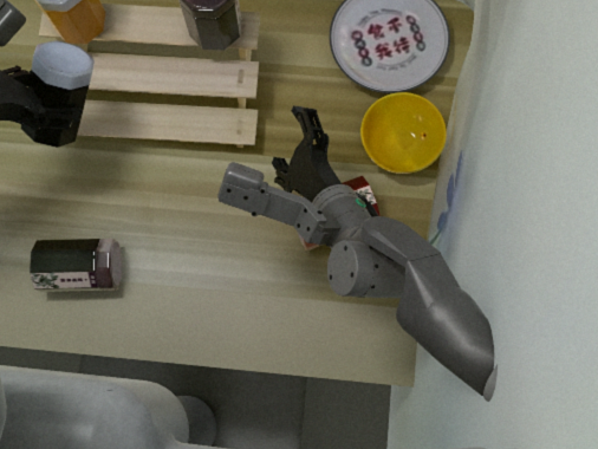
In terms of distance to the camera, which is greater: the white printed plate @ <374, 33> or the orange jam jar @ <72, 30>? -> Comparing how far the white printed plate @ <374, 33> and the orange jam jar @ <72, 30> are from the camera, the farther is the white printed plate.
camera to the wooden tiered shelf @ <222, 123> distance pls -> Relative to the camera, the wooden tiered shelf @ <222, 123> sits at a depth of 1.082 m.
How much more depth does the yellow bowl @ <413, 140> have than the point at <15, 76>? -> From the viewpoint, the yellow bowl @ <413, 140> is farther than the point at <15, 76> by approximately 0.221 m.
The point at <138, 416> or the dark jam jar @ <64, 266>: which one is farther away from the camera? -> Comparing the point at <138, 416> with the dark jam jar @ <64, 266>, the object at greater depth is the dark jam jar @ <64, 266>.
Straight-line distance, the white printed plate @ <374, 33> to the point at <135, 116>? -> The white printed plate @ <374, 33> and the point at <135, 116> sit about 0.385 m from each other.
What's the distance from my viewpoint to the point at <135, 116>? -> The camera sees the point at <135, 116> at a depth of 1.084 m.
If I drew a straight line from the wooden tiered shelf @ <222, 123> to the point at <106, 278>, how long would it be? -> The estimated distance from the point at <106, 278> to the wooden tiered shelf @ <222, 123> is 0.278 m.
